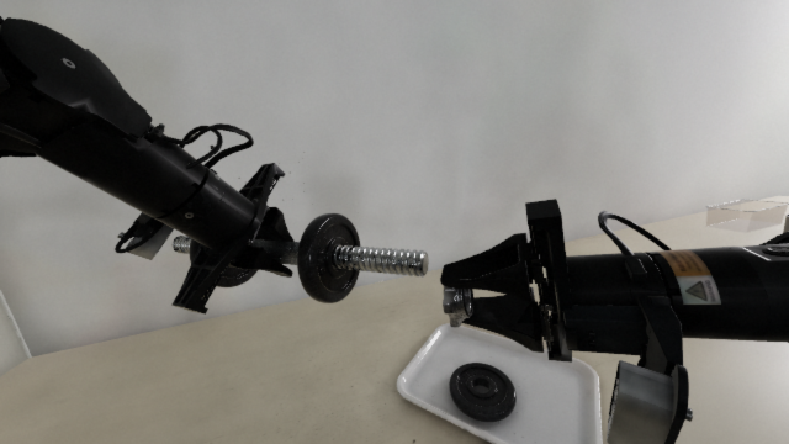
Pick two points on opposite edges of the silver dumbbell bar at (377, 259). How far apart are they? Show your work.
Actual size ≈ 9.6 cm
Edges: (331, 255), (427, 264)
Size in pixels = √((427 − 331)² + (264 − 255)²) = 96 px
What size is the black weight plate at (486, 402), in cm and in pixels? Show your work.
Actual size ≈ 9.2 cm
Edges: (450, 392), (516, 392)
Size in pixels = 516 − 450 = 66 px
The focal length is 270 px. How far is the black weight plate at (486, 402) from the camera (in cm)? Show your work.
Distance from the camera = focal length × actual size / size in pixels = 270 × 9.2 / 66 = 37.6 cm
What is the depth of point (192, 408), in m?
0.430
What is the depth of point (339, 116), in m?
0.689
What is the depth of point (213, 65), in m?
0.598
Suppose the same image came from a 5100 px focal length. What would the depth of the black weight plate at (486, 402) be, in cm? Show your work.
Distance from the camera = focal length × actual size / size in pixels = 5100 × 9.2 / 66 = 710.9 cm
